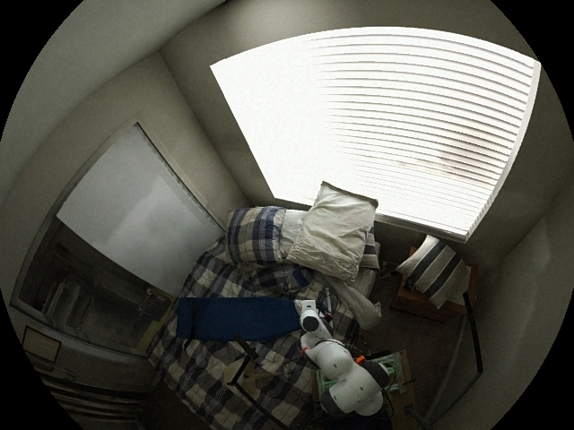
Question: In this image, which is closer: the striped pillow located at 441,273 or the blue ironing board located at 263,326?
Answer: The striped pillow

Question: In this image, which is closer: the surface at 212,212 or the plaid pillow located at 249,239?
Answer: The plaid pillow located at 249,239

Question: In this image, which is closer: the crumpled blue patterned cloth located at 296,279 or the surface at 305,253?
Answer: The surface at 305,253

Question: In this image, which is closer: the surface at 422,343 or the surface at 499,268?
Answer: The surface at 499,268

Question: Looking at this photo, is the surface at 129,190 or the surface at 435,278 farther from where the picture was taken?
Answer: The surface at 129,190

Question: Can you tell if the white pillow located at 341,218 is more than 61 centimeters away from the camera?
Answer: Yes

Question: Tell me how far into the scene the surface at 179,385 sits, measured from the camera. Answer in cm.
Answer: 111 centimeters

